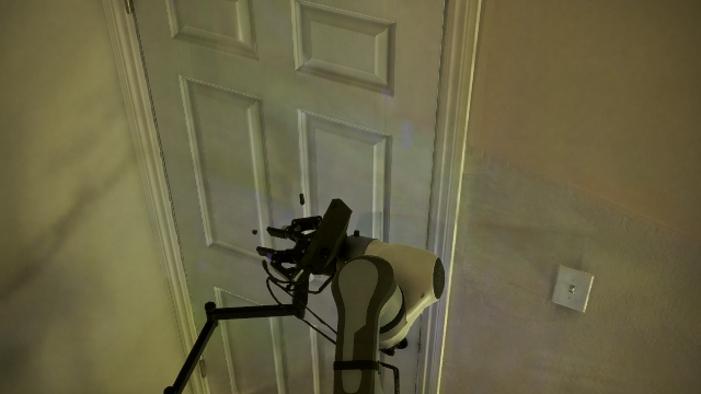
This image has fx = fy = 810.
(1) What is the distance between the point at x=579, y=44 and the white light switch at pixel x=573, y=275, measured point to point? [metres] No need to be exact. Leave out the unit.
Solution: 0.6
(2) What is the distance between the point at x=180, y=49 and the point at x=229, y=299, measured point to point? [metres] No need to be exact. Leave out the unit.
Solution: 0.9
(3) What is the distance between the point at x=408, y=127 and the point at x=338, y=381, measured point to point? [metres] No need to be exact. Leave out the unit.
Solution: 0.8
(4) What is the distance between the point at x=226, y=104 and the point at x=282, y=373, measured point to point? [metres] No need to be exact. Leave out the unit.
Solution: 1.1
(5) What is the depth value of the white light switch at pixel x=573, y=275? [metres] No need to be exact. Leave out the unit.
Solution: 1.9
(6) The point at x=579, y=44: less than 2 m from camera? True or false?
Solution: true
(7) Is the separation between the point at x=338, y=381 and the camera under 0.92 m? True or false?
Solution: false
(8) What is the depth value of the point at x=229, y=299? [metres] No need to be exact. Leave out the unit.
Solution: 2.6
